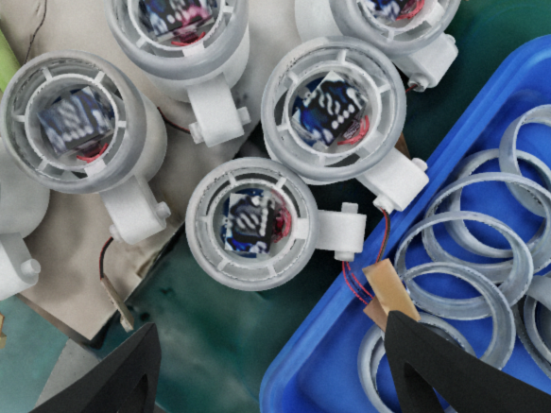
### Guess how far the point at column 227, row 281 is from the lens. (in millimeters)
~155 mm

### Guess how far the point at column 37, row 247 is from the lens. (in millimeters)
~194 mm

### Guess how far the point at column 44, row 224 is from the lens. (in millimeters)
~194 mm

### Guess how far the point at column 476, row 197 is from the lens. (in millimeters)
~213 mm

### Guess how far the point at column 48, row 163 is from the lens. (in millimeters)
~146 mm

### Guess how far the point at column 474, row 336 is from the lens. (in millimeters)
~213 mm

